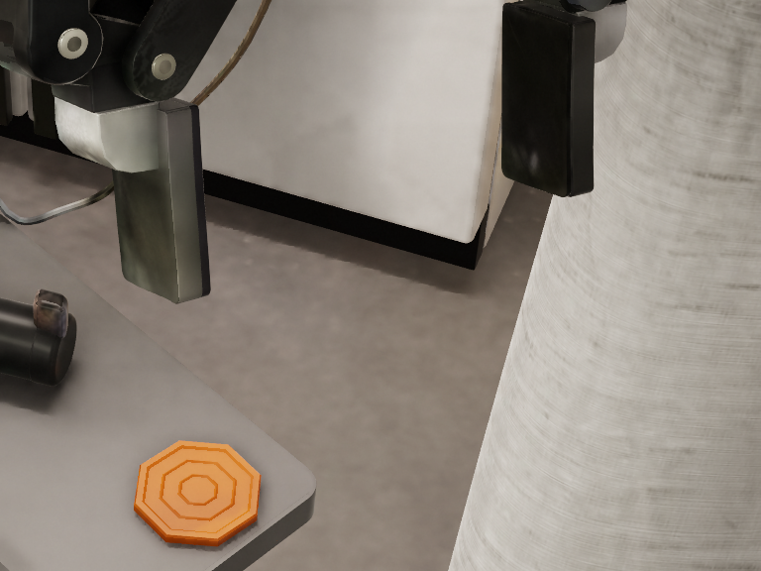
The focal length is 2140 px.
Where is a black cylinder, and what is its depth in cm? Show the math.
Pixel: (38, 333)
Edge pixels: (38, 289), (38, 383)
Size in pixels = 383 − 289 = 94 px
True size ≈ 5.1 cm
Depth = focal length × true size ÷ size in pixels = 2140 × 5.1 ÷ 94 = 116.1 cm
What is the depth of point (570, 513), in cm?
63.6
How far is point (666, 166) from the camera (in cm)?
53.3
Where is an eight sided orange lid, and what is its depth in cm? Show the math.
Pixel: (227, 497)
Edge pixels: (136, 488), (258, 498)
Size in pixels = √((258 − 136)² + (498 − 488)²) = 122 px
True size ≈ 6.3 cm
Depth = focal length × true size ÷ size in pixels = 2140 × 6.3 ÷ 122 = 110.5 cm
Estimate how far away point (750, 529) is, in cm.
63.6
